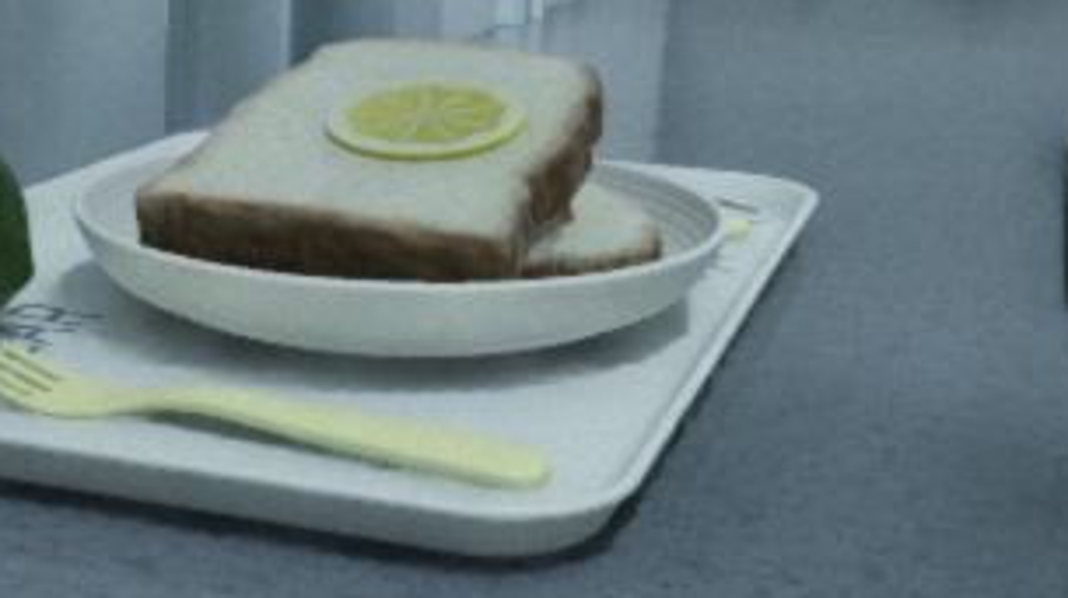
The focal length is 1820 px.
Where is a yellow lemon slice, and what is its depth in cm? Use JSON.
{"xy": [488, 113], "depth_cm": 52.3}
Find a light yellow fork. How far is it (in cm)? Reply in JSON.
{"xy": [414, 445], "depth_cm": 42.1}
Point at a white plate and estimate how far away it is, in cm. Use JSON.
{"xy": [362, 316], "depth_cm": 46.6}
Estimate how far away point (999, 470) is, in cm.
44.8
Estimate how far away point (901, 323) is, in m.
0.57
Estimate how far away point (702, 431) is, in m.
0.47
